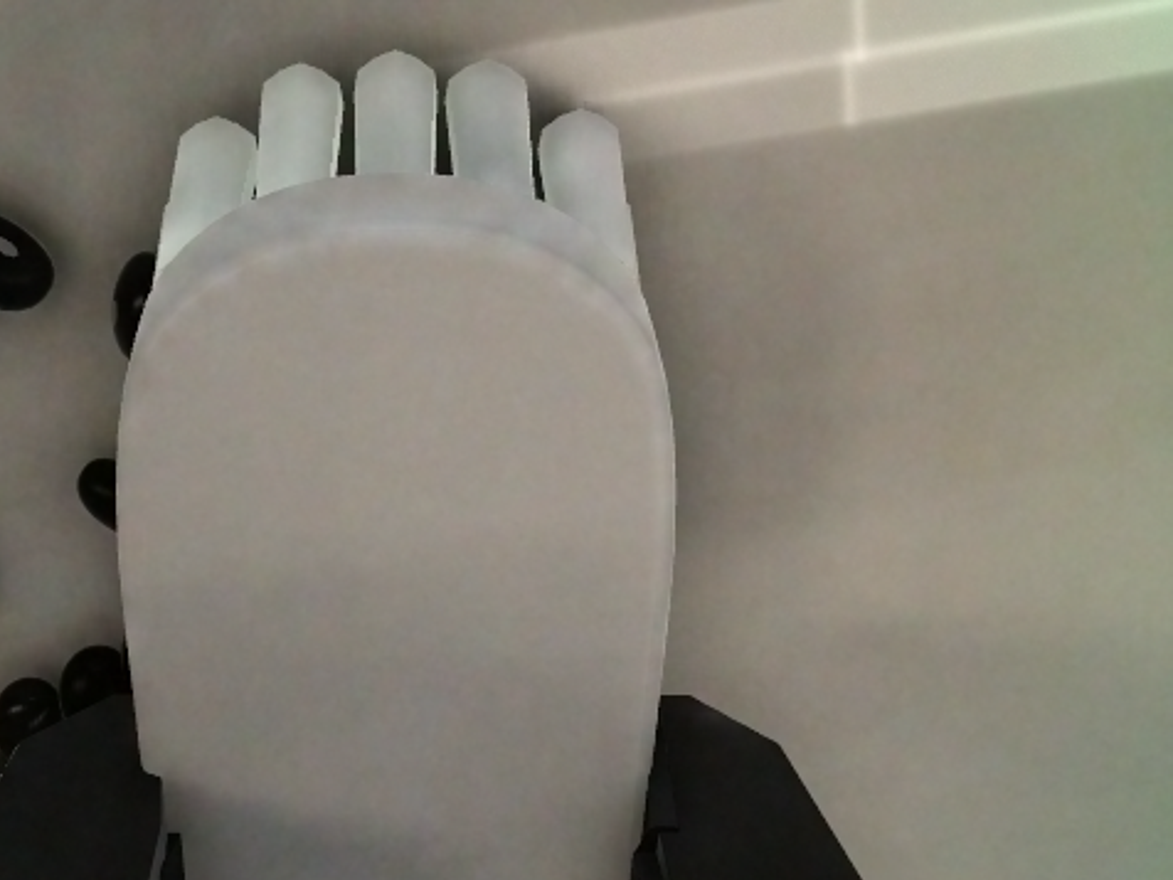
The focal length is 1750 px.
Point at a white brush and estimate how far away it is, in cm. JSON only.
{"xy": [430, 760], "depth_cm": 12.0}
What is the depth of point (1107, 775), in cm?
15.7
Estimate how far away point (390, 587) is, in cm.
11.1
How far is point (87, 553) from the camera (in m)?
0.144
